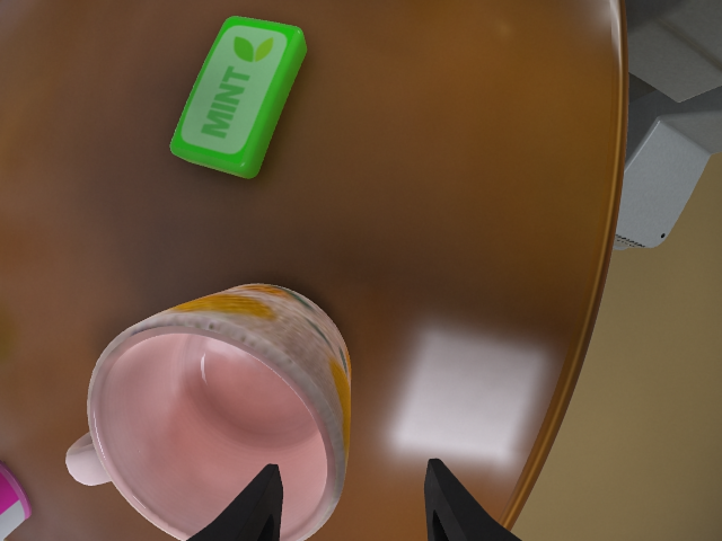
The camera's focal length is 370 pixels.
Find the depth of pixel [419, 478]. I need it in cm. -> 20
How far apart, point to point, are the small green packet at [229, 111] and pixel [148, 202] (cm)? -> 7
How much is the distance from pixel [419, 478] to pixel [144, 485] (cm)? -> 16
